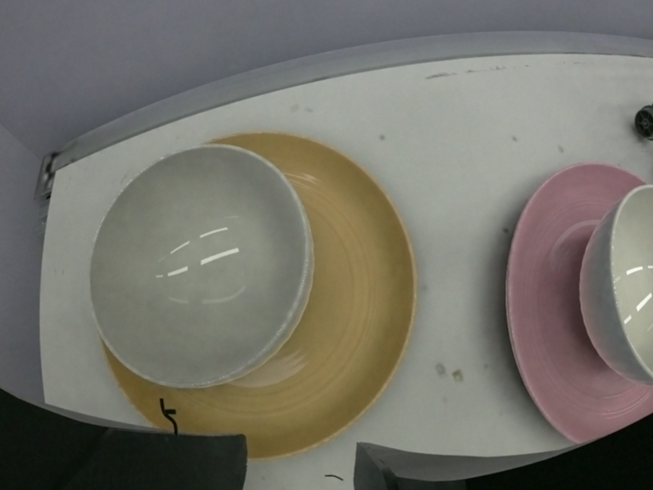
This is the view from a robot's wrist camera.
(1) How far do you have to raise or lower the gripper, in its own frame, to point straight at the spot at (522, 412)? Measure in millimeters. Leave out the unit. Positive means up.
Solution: -75
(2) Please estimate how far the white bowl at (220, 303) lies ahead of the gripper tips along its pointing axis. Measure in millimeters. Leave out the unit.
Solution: 112
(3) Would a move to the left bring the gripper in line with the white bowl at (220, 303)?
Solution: Yes.
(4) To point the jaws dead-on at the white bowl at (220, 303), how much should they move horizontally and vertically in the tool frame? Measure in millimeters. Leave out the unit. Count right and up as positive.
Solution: -58, -11
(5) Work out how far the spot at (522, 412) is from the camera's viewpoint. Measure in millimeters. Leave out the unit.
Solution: 158
